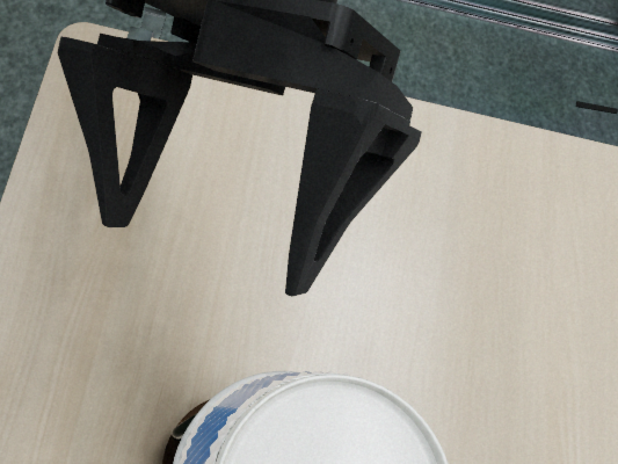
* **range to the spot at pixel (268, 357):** 52.4 centimeters
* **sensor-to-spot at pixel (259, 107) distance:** 58.9 centimeters
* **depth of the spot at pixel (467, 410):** 53.9 centimeters
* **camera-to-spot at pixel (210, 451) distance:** 16.0 centimeters
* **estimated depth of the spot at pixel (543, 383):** 55.6 centimeters
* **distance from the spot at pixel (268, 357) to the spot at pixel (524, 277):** 24.0 centimeters
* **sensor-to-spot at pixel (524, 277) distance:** 58.3 centimeters
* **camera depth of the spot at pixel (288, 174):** 57.5 centimeters
